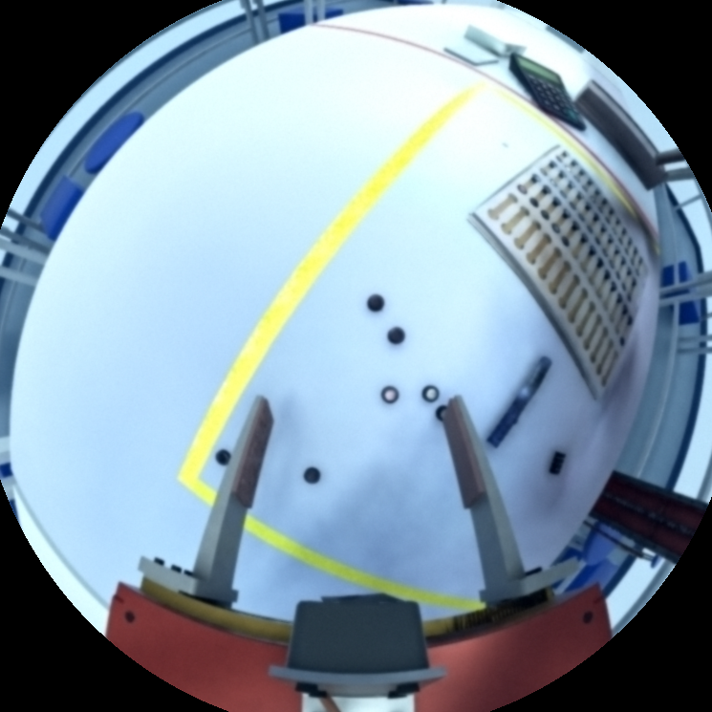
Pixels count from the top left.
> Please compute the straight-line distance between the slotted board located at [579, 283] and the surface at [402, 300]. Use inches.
7.0
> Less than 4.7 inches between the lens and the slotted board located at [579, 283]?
no
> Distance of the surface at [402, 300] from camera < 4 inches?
no
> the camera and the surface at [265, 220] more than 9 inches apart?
no
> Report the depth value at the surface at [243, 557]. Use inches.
6.2
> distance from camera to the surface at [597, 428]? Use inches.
6.9
